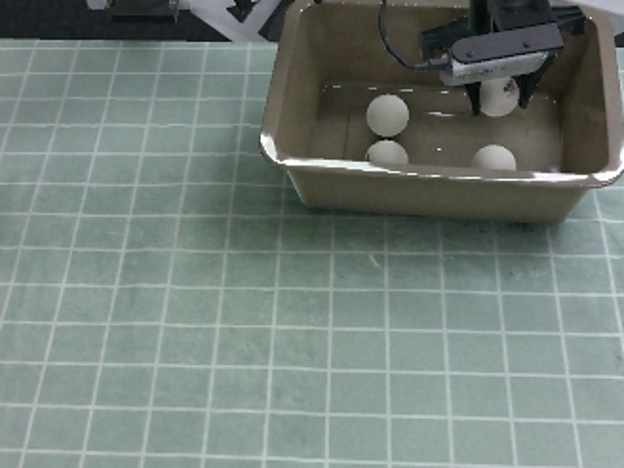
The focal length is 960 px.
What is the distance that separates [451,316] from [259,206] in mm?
207

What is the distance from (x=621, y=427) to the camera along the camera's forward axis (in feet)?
2.47

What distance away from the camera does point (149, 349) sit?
2.645 ft

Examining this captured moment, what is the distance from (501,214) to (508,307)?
3.53 inches

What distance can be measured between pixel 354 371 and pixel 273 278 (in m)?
0.12

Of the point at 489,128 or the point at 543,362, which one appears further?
the point at 489,128

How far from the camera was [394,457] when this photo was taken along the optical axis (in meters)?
0.74

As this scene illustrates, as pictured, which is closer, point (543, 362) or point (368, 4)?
point (543, 362)

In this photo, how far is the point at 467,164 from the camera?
92.0 cm

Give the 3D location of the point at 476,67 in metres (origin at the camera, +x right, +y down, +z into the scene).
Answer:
(0.130, -0.132, 0.767)

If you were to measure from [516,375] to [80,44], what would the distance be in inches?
23.35

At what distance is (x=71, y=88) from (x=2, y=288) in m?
0.26

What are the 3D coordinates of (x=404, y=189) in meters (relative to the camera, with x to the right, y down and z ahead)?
(0.080, -0.039, 0.842)

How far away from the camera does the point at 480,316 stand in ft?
2.69

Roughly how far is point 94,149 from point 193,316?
23.1 cm

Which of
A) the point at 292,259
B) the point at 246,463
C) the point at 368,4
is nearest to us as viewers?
the point at 246,463

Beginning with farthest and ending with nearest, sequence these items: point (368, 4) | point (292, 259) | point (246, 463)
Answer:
point (368, 4)
point (292, 259)
point (246, 463)

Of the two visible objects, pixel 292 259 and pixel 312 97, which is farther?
pixel 312 97

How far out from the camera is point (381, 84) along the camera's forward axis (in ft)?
3.25

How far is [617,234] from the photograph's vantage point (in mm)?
866

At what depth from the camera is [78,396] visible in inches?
30.79

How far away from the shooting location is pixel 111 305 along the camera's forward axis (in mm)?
837

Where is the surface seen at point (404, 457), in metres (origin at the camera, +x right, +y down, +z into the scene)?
(0.070, 0.171, 0.743)
